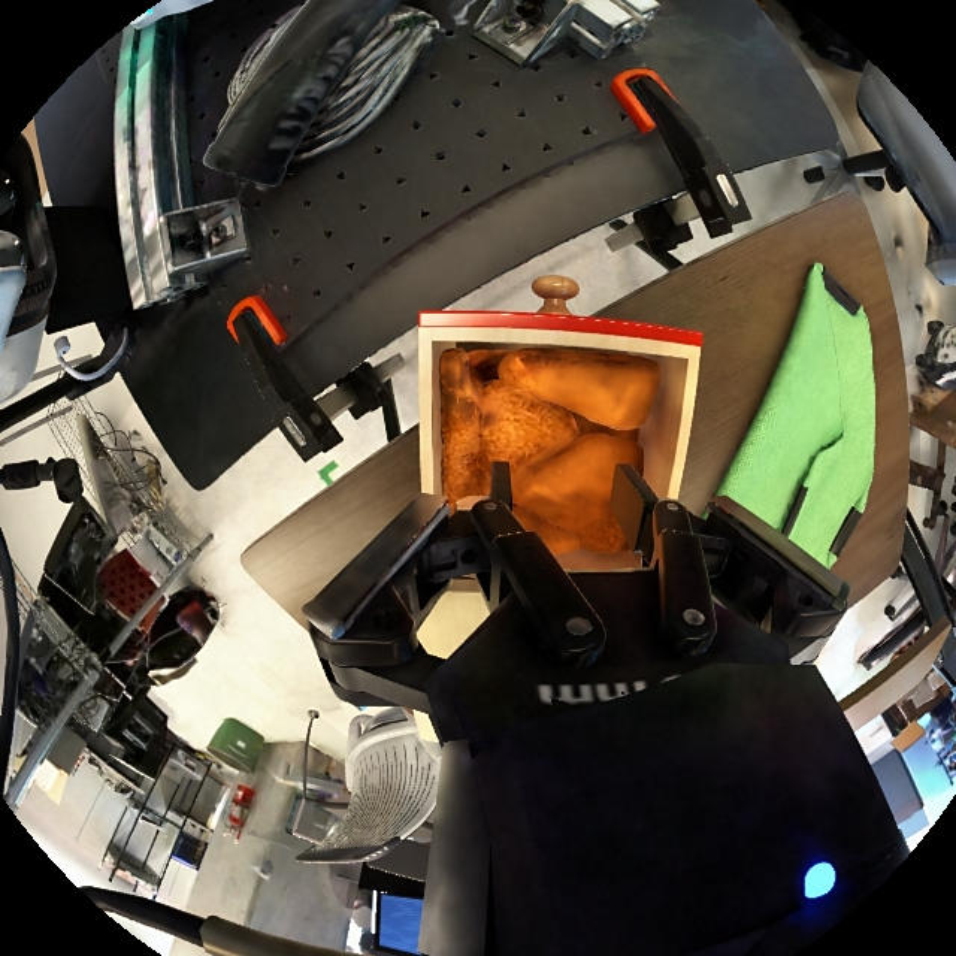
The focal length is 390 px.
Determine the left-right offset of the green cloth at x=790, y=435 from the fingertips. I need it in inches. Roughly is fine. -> Right: 8in
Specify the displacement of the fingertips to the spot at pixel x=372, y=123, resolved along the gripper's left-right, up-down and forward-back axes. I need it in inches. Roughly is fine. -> Left: 4in, up: 7in and forward: 2in
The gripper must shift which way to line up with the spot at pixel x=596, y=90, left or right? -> Right
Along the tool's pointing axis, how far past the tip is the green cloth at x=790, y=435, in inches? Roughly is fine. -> Roughly 3in
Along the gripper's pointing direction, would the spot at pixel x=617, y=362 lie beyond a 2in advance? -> No
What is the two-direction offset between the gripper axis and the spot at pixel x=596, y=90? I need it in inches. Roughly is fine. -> Right: 1in and up: 8in
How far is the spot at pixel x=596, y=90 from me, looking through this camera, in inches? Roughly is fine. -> Roughly 5in
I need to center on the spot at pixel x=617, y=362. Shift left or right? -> Right
